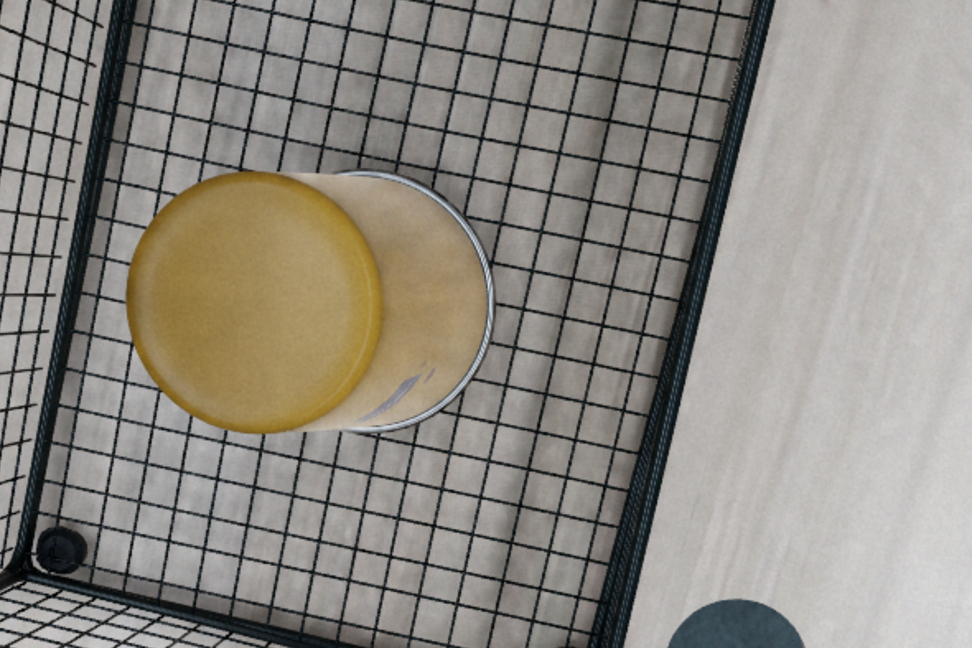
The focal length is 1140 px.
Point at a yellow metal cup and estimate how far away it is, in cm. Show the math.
Position in the image: (359, 319)
Endpoints: (310, 173), (310, 432)
Size in pixels = 432 − 173 = 259 px
Real size ≈ 6.1 cm
Depth = focal length × real size ÷ size in pixels = 1140 × 6.1 ÷ 259 = 26.8 cm
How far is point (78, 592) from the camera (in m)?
0.390
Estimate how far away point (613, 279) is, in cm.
36.9
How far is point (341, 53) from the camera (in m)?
0.368
